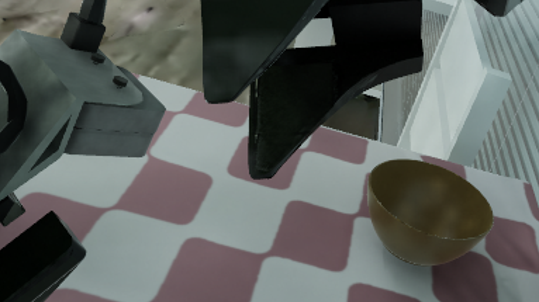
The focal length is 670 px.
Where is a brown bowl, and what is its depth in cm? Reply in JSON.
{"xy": [442, 214], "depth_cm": 65.8}
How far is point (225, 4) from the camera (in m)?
0.285
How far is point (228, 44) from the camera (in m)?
0.284
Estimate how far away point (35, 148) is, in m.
0.239
